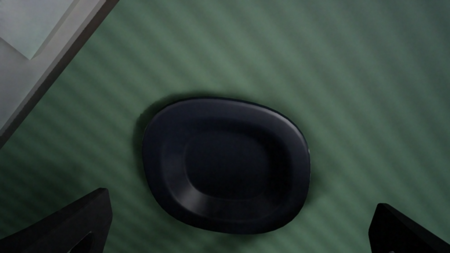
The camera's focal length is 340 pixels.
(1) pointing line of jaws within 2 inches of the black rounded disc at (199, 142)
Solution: Yep
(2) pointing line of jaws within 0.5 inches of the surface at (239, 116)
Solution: Nope
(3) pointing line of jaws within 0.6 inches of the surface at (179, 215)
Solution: Nope
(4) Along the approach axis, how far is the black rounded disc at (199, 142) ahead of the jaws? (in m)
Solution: Something like 0.019 metres.
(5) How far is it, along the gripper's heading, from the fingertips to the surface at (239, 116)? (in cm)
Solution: 1.4 centimetres from the fingertips.
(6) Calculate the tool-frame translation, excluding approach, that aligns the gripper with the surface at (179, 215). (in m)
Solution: It's 0.024 metres left and 0.018 metres down in the gripper's frame.
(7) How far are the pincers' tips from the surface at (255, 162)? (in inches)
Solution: That's about 0.8 inches.
